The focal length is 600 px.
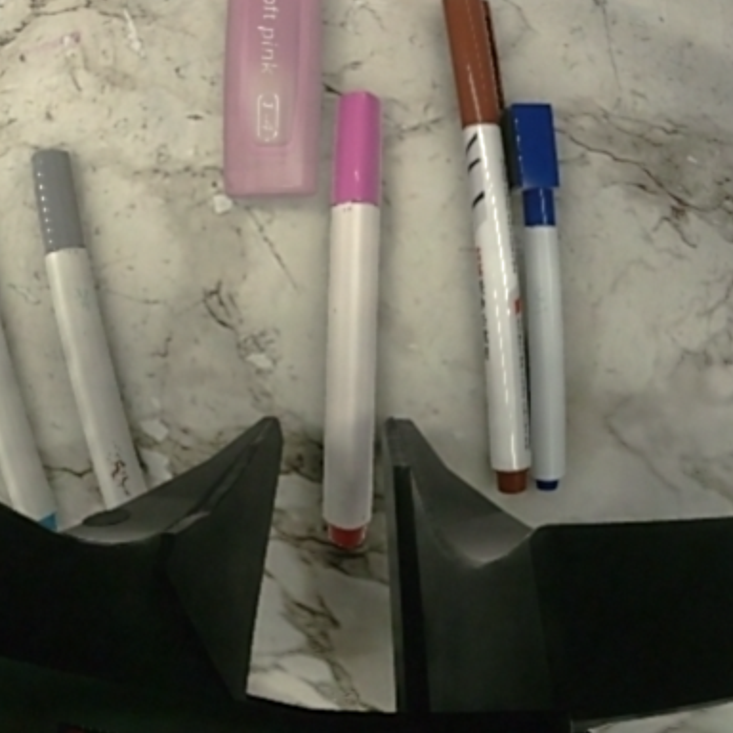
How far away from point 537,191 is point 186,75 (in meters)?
0.10

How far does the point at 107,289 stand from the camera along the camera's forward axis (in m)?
0.16

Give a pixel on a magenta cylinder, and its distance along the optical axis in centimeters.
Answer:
(346,180), 14.9 centimeters

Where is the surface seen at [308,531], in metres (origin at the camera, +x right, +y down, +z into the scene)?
(-0.017, 0.049, 0.172)

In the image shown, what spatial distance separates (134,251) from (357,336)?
70mm

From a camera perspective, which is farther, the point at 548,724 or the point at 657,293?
the point at 657,293

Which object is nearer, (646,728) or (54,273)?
(54,273)

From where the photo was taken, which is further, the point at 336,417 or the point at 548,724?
the point at 336,417

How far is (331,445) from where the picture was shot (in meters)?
0.16

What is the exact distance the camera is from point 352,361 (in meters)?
0.15

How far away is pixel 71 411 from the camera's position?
0.17 metres

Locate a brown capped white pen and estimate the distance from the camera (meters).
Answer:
[480, 83], 0.145 meters

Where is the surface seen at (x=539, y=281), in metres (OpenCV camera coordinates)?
(0.046, -0.023, 0.153)

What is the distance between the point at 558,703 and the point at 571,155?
15.9cm

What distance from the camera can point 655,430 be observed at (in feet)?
0.56

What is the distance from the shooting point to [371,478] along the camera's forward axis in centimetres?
16.5

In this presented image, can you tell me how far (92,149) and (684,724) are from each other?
29.3 centimetres

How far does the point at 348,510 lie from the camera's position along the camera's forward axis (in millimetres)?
157

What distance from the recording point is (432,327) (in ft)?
0.54

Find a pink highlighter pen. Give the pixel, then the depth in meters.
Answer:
(289,4), 0.137 meters
